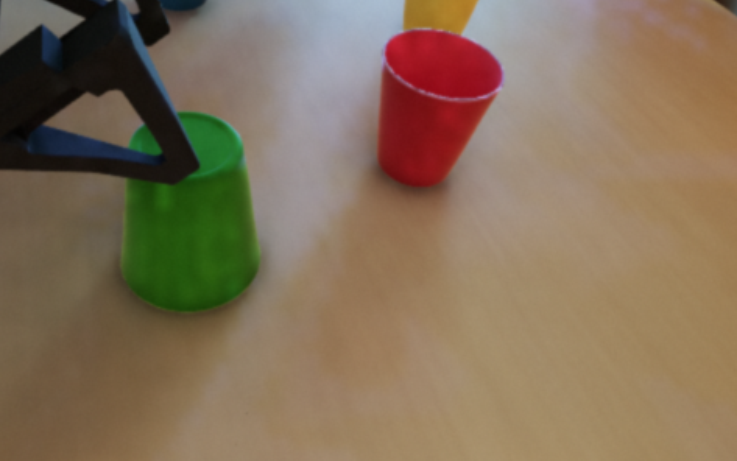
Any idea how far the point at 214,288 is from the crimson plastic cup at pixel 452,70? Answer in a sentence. The point at 214,288 and the crimson plastic cup at pixel 452,70 sit about 214 mm from each other.
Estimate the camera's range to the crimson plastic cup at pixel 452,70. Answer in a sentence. The depth of the crimson plastic cup at pixel 452,70 is 403 mm.
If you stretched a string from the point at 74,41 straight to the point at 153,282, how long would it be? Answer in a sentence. The distance separating the point at 74,41 and the point at 153,282 is roughly 157 mm.
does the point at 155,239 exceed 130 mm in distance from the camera Yes
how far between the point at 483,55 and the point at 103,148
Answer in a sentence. The direct distance between the point at 483,55 and the point at 103,148 works out to 257 mm.
